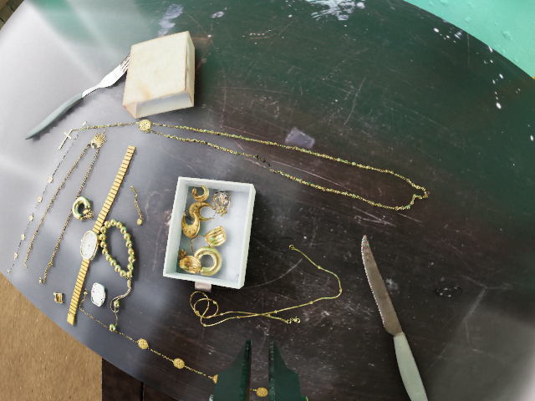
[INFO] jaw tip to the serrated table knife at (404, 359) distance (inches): 6
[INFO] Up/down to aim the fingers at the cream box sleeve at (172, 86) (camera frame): up
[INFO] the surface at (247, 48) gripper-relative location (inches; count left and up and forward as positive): +1, +9, +7
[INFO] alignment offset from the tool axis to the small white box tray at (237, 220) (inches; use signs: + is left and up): +1, +2
